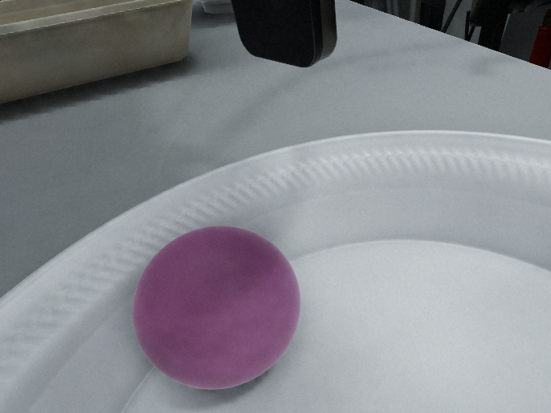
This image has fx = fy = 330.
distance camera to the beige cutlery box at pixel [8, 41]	27.4 centimeters
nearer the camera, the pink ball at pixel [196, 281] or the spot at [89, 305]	the pink ball at pixel [196, 281]
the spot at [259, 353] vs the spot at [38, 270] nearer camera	the spot at [259, 353]
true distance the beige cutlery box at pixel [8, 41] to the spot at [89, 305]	26.1 centimeters
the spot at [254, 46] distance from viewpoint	7.4 centimeters
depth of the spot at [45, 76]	30.2 centimeters
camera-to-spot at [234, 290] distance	6.8 centimeters
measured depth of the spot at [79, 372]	8.9 centimeters
